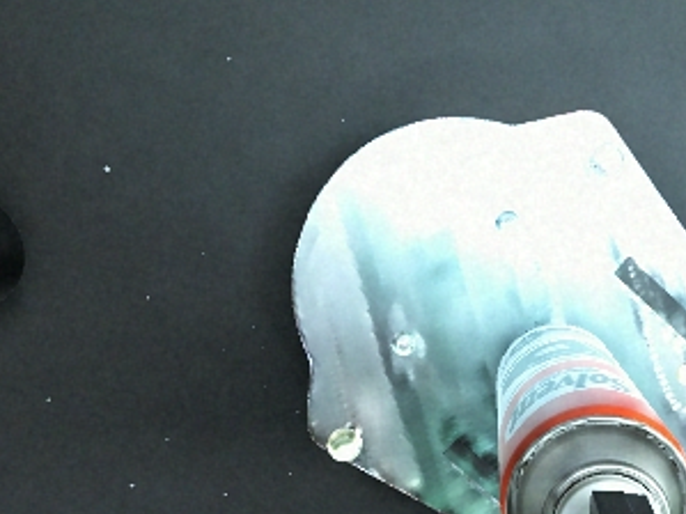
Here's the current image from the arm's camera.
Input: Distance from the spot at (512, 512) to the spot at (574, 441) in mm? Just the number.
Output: 26
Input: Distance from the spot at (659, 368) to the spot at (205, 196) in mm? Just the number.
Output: 218
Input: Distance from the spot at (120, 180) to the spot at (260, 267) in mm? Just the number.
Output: 72
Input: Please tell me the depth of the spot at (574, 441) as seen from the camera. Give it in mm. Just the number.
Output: 180
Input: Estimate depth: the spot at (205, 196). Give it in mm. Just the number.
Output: 365
